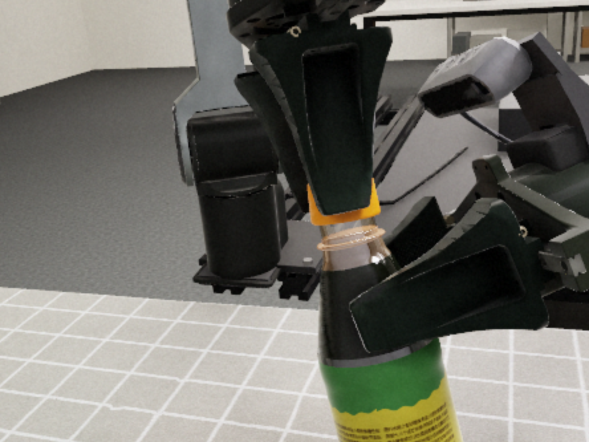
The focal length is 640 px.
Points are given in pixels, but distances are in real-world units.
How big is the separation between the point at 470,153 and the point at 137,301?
603 mm

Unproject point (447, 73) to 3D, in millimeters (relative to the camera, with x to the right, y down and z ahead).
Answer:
(77, -74, 320)

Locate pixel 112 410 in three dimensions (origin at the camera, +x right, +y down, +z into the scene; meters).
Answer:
(-0.131, 0.136, 0.467)

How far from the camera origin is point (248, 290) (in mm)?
2170

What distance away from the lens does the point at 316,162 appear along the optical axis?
260 millimetres

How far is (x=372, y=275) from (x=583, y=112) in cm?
11.8

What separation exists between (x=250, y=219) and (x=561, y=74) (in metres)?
0.349

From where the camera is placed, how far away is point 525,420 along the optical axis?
41.8 cm

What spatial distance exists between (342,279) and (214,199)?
1.040 ft

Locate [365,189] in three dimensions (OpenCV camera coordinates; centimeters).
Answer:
(3.0, -1.3, 26.7)

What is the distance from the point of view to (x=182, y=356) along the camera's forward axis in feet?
1.716

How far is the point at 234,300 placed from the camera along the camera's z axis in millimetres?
2111

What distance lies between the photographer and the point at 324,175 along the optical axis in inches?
10.30

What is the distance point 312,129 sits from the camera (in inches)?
10.22

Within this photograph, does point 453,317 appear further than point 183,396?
No

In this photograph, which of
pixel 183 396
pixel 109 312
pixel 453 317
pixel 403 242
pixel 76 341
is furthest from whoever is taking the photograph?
pixel 109 312

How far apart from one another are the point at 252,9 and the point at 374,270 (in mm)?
118

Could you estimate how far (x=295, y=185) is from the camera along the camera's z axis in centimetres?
29.9

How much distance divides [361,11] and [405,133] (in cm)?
86.0

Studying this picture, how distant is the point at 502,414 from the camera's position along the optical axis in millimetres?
425

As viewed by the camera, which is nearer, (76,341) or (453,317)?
(453,317)

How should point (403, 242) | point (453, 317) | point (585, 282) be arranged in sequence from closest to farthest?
point (585, 282) < point (453, 317) < point (403, 242)

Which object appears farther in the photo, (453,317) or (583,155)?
(583,155)
